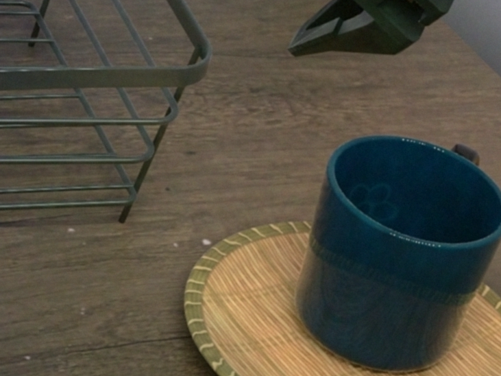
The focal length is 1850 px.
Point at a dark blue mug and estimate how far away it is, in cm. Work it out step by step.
Position in the image: (417, 250)
Opposite edges: (373, 369), (430, 142)
Size in the image = √((430 − 373)² + (369 − 142)²) = 234 px
Real size ≈ 11.8 cm
Depth = focal length × real size / size in the image = 1850 × 11.8 / 234 = 93.3 cm
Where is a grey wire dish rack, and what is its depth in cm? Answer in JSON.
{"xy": [133, 79], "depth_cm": 86.3}
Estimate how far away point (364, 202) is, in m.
0.933
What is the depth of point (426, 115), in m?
1.140
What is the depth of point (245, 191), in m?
1.015
